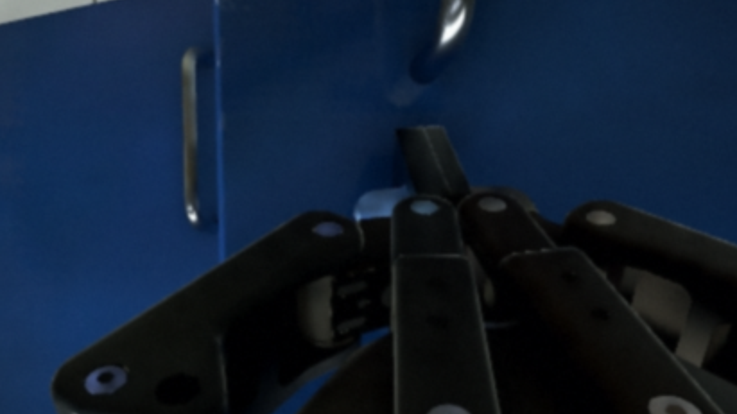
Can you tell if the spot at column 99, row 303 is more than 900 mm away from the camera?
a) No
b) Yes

a

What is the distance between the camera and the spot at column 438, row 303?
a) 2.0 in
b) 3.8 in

b

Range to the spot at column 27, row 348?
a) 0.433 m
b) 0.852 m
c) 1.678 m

a

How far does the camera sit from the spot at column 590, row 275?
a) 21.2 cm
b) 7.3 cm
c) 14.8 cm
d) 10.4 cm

d

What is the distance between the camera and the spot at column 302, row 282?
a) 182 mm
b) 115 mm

b

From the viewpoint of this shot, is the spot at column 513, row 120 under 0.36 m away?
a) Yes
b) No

a

